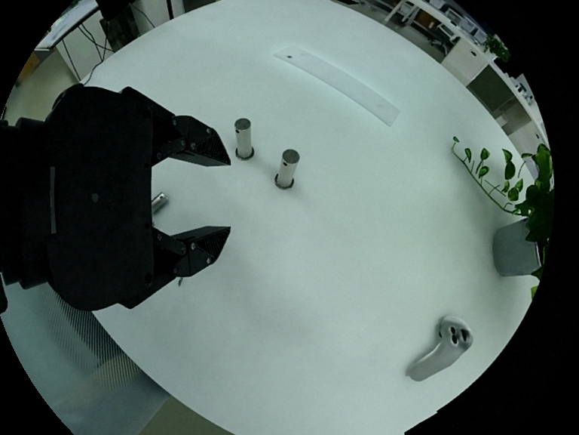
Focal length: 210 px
Of the white strip at column 377, row 106 and the grey curved handle at column 455, row 340, nearest the camera position is the grey curved handle.
The green plant at column 513, row 253 lies at roughly 25.7 centimeters from the camera.
In the real scene, the point at column 494, row 284 and the point at column 332, row 306 are separated by 41.5 centimeters, point to point.
Between the point at column 494, row 284 and the point at column 332, row 306, the nearer to the camera turns out to be the point at column 332, row 306.
The z-distance from the camera to the point at column 516, row 273 is 25.2 centimeters.
